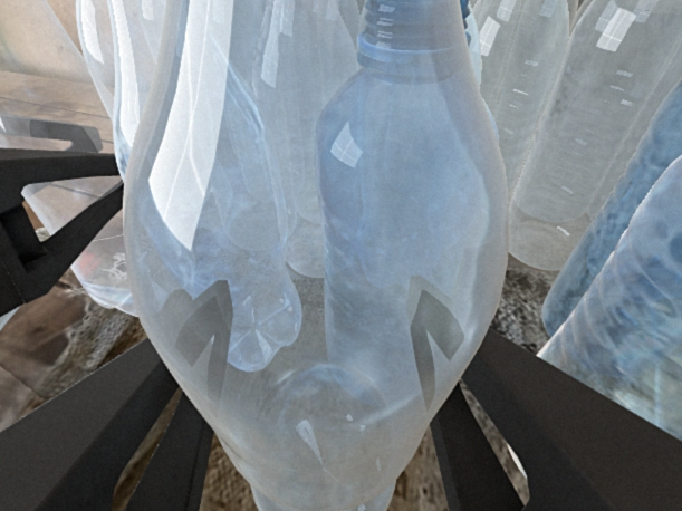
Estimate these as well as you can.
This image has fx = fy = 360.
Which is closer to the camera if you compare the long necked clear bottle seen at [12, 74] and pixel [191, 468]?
pixel [191, 468]

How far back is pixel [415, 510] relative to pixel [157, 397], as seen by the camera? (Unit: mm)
about 124 millimetres

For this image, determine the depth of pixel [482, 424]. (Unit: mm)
about 215 millimetres

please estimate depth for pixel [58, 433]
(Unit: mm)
about 51 millimetres

